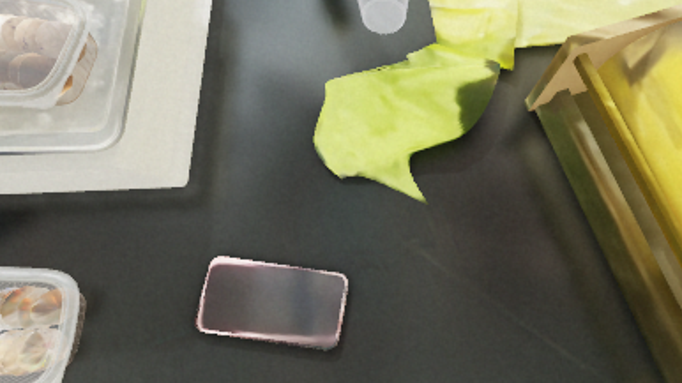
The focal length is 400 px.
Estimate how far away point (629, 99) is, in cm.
41.8
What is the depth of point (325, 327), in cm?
42.7
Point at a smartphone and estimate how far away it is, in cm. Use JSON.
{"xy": [295, 300], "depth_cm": 43.5}
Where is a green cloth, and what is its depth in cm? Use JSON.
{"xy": [400, 110], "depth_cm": 49.3}
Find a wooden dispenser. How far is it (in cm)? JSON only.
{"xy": [575, 89], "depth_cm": 49.5}
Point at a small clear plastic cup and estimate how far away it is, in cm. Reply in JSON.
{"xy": [387, 6], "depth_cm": 48.7}
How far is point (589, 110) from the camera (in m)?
0.51
